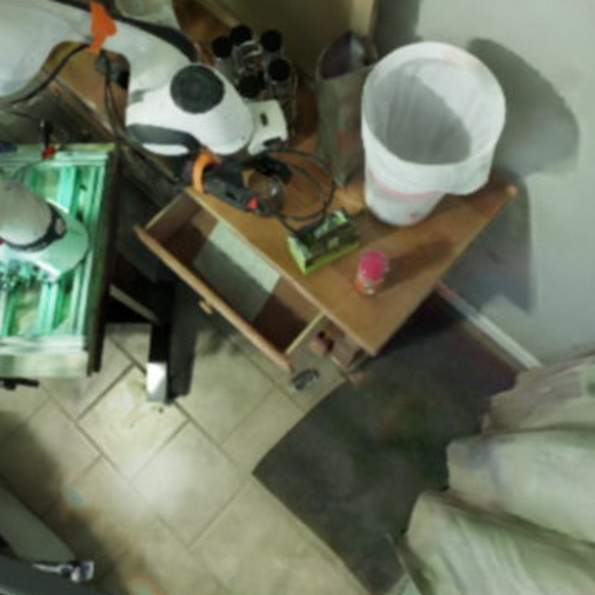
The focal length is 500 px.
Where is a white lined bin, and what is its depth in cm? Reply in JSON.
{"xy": [425, 87], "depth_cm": 92.2}
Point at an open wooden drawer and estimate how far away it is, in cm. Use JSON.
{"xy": [285, 342], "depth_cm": 128.4}
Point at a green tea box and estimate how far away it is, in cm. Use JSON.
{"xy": [315, 247], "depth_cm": 95.3}
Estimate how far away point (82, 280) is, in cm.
117.0
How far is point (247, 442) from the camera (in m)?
1.833
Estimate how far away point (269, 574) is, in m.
1.708
